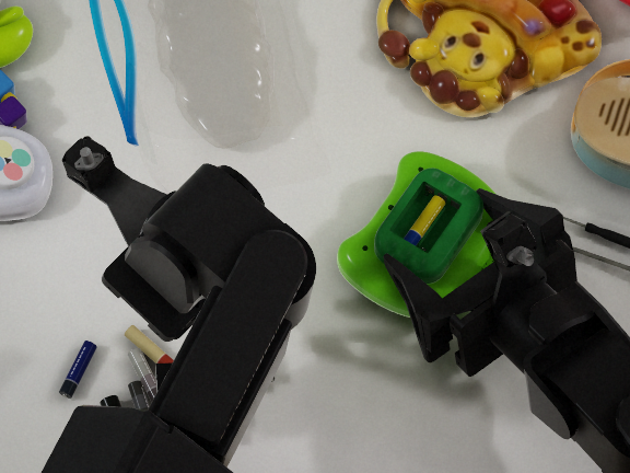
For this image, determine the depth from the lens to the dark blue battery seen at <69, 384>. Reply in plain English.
From the viewpoint of this photo, the dark blue battery seen at <69, 384> is 8.0 ft away.
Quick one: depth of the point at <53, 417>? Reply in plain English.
The point at <53, 417> lies at roughly 8.0 ft from the camera.
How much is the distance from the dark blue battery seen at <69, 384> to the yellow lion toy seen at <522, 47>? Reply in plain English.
The real-world distance between the dark blue battery seen at <69, 384> and the yellow lion toy seen at <522, 47> is approximately 1.4 ft.
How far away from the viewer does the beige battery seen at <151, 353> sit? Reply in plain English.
From the viewpoint of this photo, the beige battery seen at <151, 353> is 8.1 ft away.
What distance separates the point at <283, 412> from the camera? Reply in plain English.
The camera is separated from the point at <283, 412> by 8.0 ft.
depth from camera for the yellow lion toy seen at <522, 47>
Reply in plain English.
As far as I can tell, the yellow lion toy seen at <522, 47> is 8.4 ft from the camera.
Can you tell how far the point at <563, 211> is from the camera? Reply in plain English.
The distance from the camera to the point at <563, 211> is 8.3 ft.
